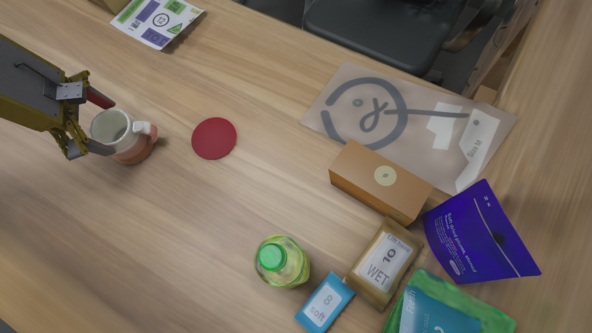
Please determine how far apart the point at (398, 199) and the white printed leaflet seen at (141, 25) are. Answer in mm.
666 mm

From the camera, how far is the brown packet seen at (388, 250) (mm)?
529 mm

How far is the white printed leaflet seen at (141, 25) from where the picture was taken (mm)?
759 mm

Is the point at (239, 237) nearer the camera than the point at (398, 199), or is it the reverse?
the point at (398, 199)

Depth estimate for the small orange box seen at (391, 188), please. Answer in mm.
514 mm

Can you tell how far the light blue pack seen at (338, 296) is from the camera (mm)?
524 mm

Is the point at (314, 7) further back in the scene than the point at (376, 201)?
yep

